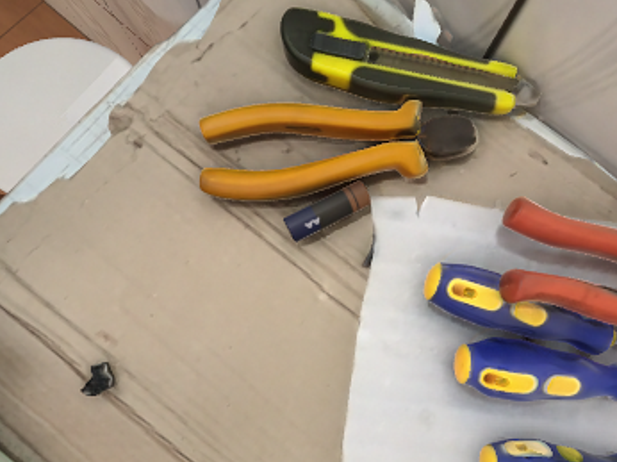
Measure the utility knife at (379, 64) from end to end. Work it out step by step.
Physical size ~ 15.4 cm
Endpoints: (281, 36), (525, 106)
Size in the image = sqrt((525 - 281)**2 + (106 - 36)**2) = 254 px
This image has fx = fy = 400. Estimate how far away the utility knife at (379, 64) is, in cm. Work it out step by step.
Depth = focal length * physical size / size in the image = 400 * 15.4 / 254 = 24.3 cm
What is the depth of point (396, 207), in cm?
23.7
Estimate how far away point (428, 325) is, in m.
0.233
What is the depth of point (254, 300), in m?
0.229
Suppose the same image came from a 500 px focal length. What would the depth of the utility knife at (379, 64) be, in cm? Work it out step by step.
Depth = focal length * physical size / size in the image = 500 * 15.4 / 254 = 30.3 cm
